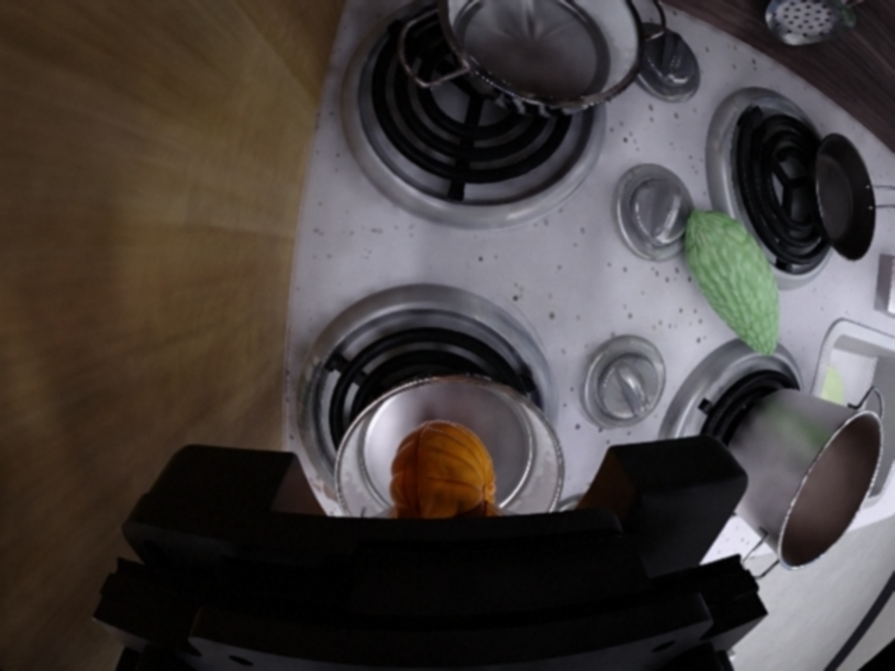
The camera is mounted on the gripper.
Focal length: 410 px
What is the Euclidean distance from the gripper fingertips to the silver slotted skimmer seen at (x=786, y=38)?
a) 30 centimetres
b) 93 centimetres
c) 163 centimetres
d) 53 centimetres

a) 30 centimetres

Give the end-effector-frame move to the green toy vegetable seen at (x=723, y=257), all three parts.
a) 13 centimetres right, 9 centimetres up, 4 centimetres forward
b) 13 centimetres left, 9 centimetres down, 4 centimetres forward
c) 13 centimetres left, 9 centimetres up, 4 centimetres forward
d) 13 centimetres right, 9 centimetres down, 4 centimetres forward

a) 13 centimetres right, 9 centimetres up, 4 centimetres forward

Check whether the small silver pot seen at (x=557, y=56) lies right of the TCP.
a) No
b) Yes

b) Yes

How far is the small silver pot seen at (x=557, y=56) in front of your fingers, counting only the direction they point?
a) 8 centimetres
b) 6 centimetres

a) 8 centimetres

how about the small silver pot seen at (x=557, y=56), up or down from the tool axis in the gripper cam?
a) down
b) up

b) up

